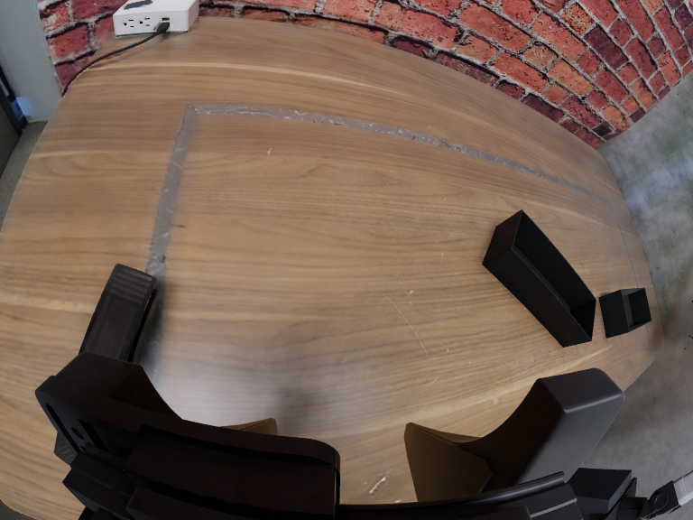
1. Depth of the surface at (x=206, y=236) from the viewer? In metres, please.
Approximately 0.256 m.
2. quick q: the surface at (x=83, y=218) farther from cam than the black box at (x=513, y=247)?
Nope
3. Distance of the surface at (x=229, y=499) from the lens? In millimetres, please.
I'd estimate 26 mm.
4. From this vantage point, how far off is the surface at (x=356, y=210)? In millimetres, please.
Depth: 320 mm.
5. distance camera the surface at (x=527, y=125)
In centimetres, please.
Close to 57.8 cm.
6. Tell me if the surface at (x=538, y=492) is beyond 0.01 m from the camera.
Yep
